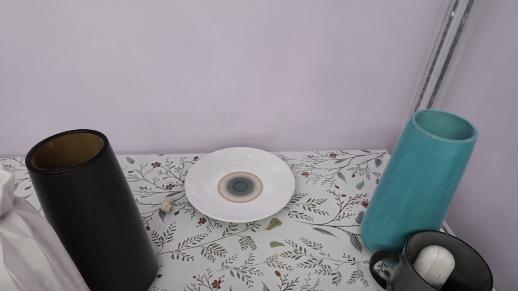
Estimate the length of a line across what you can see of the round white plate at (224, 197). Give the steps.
Physical size ≈ 19.5 cm
Edge pixels: (184, 184), (295, 184)
Size in the image = 295 - 184 = 111 px
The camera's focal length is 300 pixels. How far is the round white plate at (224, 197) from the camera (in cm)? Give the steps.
Depth = focal length × physical size / size in the image = 300 × 19.5 / 111 = 52.7 cm
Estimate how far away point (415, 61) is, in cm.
56.7
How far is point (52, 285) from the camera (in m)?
0.258
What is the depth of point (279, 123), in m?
0.627
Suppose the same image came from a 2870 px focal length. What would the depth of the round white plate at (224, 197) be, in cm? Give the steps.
Depth = focal length × physical size / size in the image = 2870 × 19.5 / 111 = 504.2 cm
